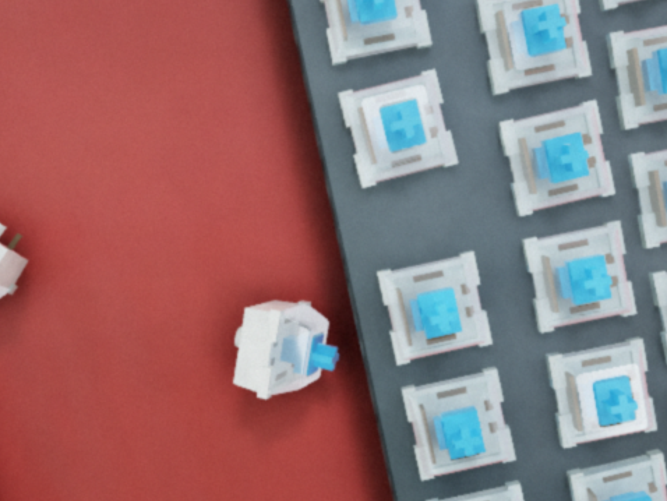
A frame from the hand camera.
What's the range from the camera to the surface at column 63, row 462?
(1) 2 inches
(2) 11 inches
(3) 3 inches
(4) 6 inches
4
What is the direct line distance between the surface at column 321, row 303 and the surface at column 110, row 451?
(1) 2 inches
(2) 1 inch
1
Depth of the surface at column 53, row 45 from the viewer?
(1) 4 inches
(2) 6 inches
2
